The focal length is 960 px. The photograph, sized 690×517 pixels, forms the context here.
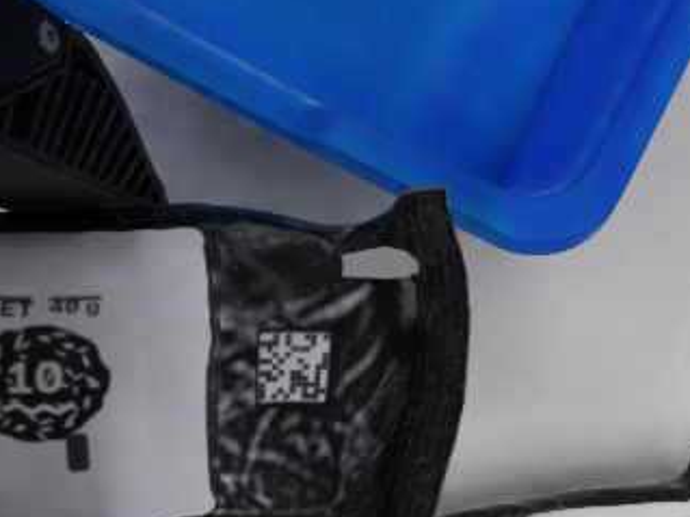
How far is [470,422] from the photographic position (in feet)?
1.041

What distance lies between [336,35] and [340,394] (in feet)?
0.622

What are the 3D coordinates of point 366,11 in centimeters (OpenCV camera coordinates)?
(0.8, -8.6, 33.5)

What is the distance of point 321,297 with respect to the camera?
0.173 metres

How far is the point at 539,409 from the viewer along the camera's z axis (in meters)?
0.319

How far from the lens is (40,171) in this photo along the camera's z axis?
0.507 ft

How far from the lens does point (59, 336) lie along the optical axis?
0.168 m

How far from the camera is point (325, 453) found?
0.565ft

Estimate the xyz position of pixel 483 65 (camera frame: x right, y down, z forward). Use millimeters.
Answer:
(49, -68, 334)

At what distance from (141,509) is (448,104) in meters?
0.201

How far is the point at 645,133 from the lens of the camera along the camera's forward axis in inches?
9.95

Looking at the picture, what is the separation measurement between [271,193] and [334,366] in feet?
0.526

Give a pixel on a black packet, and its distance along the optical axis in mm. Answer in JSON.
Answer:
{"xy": [128, 342], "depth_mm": 169}

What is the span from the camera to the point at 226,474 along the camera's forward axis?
0.561 ft
